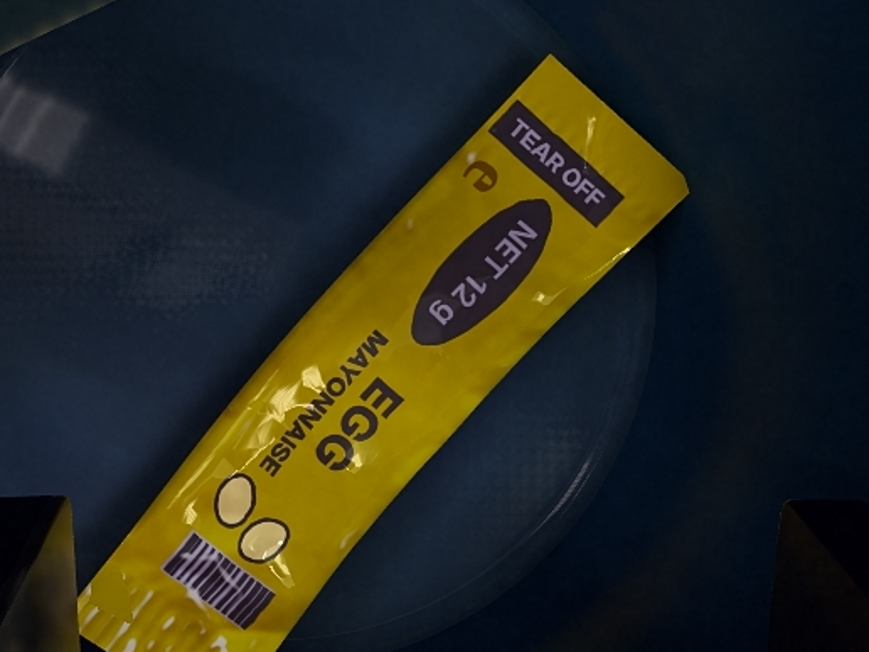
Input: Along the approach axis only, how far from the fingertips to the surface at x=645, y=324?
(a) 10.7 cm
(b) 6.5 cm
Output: (b)
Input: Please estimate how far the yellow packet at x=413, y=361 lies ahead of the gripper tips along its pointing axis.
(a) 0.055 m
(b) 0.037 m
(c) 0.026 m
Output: (a)
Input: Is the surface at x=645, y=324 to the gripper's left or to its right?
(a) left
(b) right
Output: (b)
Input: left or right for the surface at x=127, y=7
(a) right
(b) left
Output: (b)
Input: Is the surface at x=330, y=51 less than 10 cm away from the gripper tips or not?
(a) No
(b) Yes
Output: (b)
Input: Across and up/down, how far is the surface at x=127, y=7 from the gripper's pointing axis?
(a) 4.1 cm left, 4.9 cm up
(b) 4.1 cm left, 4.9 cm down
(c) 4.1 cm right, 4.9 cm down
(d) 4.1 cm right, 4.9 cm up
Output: (a)
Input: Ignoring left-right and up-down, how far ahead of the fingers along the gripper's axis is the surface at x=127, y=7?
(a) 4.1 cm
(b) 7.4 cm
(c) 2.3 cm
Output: (b)
